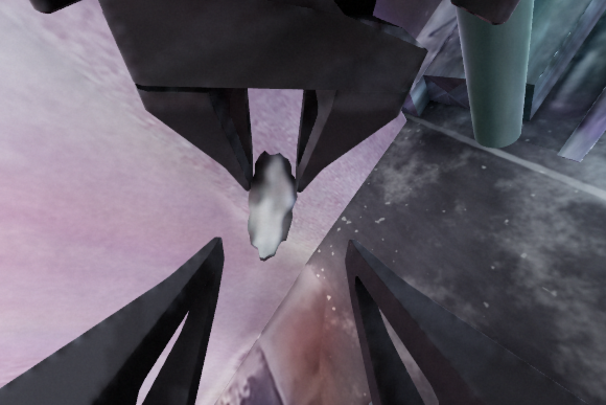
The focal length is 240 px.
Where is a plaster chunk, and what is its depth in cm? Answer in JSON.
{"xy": [277, 195], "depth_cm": 12.6}
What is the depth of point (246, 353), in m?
0.37
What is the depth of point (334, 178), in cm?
33.6
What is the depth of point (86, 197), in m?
0.20
